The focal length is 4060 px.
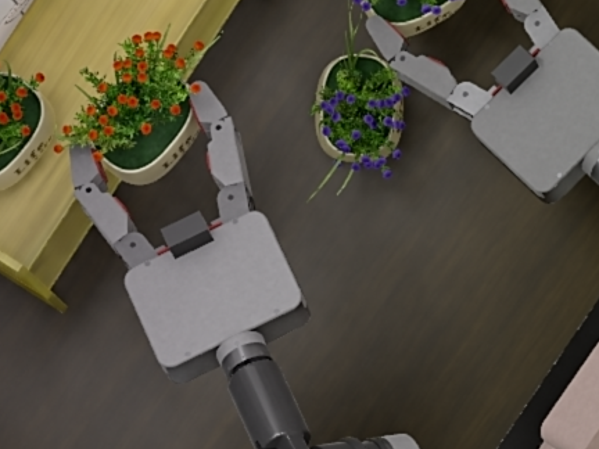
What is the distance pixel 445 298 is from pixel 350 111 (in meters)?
0.240

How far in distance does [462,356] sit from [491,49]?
330 mm

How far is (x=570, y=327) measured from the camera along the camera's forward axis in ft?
14.067

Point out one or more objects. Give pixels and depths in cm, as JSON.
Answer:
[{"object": "red flowered plant", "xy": [146, 121], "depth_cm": 380.5}]

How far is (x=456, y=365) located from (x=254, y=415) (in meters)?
0.671

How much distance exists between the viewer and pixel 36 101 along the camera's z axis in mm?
3927

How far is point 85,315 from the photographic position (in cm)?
431.2

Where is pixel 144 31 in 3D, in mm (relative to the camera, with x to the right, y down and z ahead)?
(-152, -190, 3993)

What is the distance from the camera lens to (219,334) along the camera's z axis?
3.700 metres

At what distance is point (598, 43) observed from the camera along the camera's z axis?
169.94 inches

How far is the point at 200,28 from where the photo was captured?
416.7 cm

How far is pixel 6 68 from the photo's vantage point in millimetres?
3996

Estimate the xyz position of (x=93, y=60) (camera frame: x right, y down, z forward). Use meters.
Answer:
(-0.202, -0.161, 3.992)

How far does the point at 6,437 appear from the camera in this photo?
4.302 meters

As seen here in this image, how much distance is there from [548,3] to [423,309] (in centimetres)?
35.4
